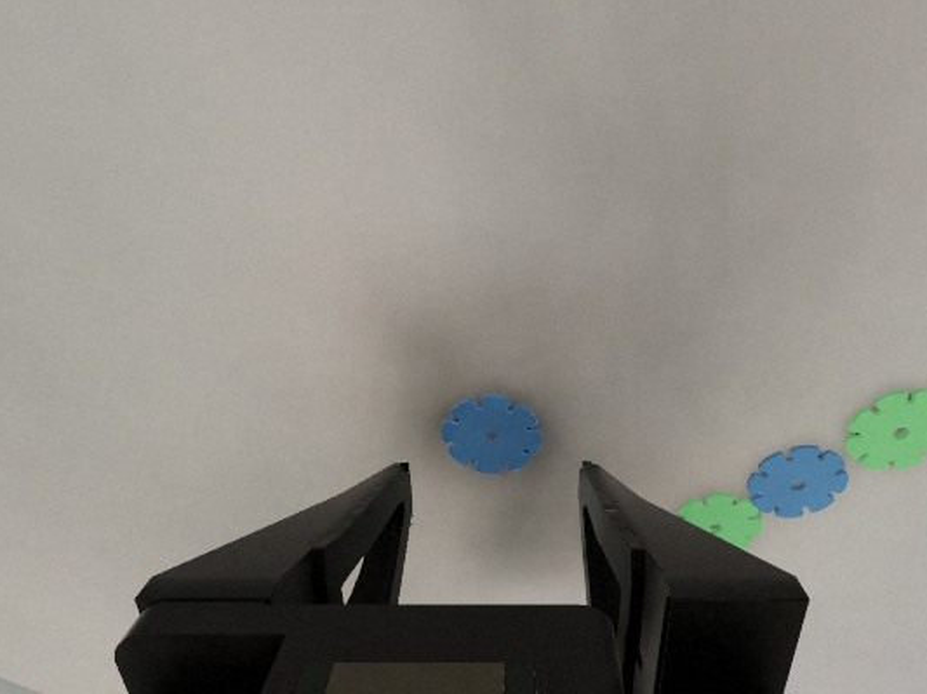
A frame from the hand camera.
<question>is the green snowflake block at (x=910, y=444) more right than the gripper fingers
[1] No
[2] Yes</question>
<answer>[2]</answer>
<question>How far forward is the green snowflake block at (x=910, y=444), measured from the fingertips along where the gripper points (centimeters)?</question>
<answer>2 centimetres.</answer>
<question>Give the two-axis move, ignoring depth, that centers the gripper on the surface at (x=7, y=550).
[1] left 20 centimetres / down 7 centimetres
[2] right 20 centimetres / down 7 centimetres
[3] left 20 centimetres / up 7 centimetres
[4] right 20 centimetres / up 7 centimetres</question>
<answer>[1]</answer>
